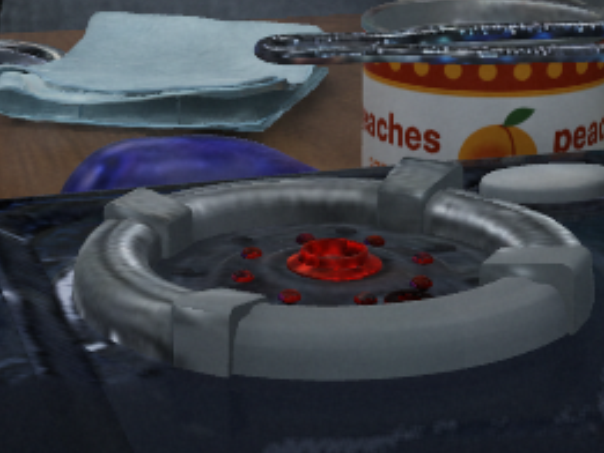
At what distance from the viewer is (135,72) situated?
0.571m

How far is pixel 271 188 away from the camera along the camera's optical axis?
296 millimetres

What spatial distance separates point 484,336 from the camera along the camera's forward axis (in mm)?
235

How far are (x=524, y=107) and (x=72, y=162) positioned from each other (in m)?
0.162

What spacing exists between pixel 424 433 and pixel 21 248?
0.333 feet

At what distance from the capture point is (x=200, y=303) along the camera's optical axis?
9.06 inches

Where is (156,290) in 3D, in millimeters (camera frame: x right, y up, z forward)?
(-22, -10, 243)

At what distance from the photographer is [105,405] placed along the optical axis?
22.1 centimetres

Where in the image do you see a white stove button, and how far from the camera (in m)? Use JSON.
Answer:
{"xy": [538, 186], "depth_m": 0.313}

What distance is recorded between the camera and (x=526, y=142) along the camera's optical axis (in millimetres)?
398

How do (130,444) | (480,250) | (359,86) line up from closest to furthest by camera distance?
(130,444)
(480,250)
(359,86)

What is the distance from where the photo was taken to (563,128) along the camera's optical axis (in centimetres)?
40.0

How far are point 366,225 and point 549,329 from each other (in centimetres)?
6.0

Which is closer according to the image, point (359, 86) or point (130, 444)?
point (130, 444)

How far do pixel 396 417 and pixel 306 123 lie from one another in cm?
33.3

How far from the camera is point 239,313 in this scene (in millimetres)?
231

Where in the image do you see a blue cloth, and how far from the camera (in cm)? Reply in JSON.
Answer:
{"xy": [197, 88], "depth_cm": 53.0}

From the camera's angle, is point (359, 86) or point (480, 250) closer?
point (480, 250)

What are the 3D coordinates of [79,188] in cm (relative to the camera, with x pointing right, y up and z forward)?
(-5.1, 0.9, 36.0)
